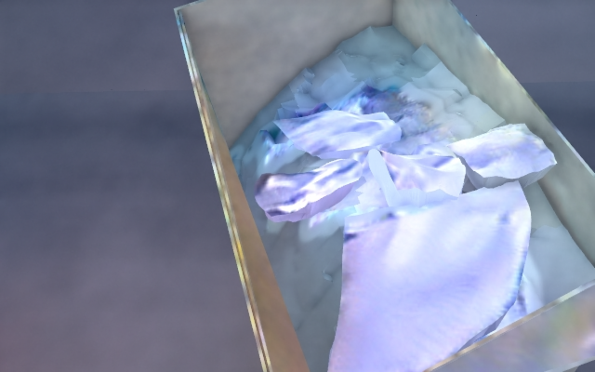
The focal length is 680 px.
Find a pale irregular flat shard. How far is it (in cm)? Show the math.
Location: (342, 131)
Endpoints: (284, 134), (401, 134)
Size in pixels = 401 − 284 = 117 px
Physical size ≈ 15.3 cm
Depth = focal length × physical size ÷ size in pixels = 680 × 15.3 ÷ 117 = 88.9 cm
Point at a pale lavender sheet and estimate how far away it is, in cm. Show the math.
Location: (399, 322)
Endpoints: (342, 276), (522, 276)
Size in pixels = 522 − 342 = 180 px
Physical size ≈ 18.1 cm
Depth = focal length × physical size ÷ size in pixels = 680 × 18.1 ÷ 180 = 68.4 cm
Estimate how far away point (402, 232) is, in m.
0.71
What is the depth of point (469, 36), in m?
0.81
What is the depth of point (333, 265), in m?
0.80
